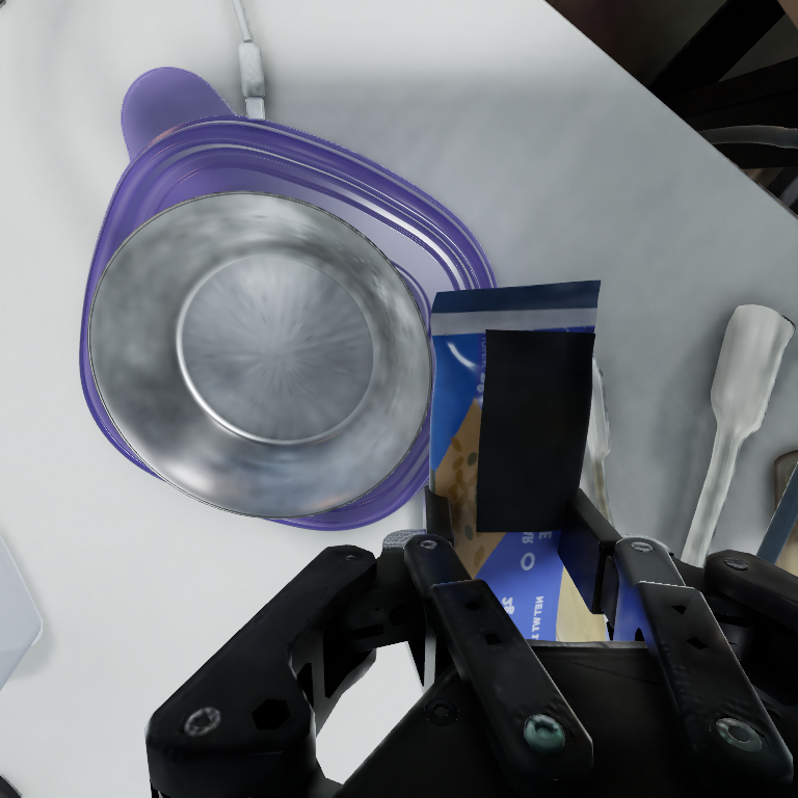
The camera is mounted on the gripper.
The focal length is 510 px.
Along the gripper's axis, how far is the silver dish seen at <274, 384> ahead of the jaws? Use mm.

Roughly 66 mm ahead of the tips.

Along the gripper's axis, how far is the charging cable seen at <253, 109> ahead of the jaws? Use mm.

Roughly 50 mm ahead of the tips.

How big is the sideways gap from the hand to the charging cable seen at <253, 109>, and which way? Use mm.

88 mm to the left.

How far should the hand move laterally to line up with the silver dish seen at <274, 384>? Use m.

0.090 m to the left or so.

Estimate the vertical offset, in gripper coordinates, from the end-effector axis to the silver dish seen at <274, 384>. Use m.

The gripper should go 0.029 m up.

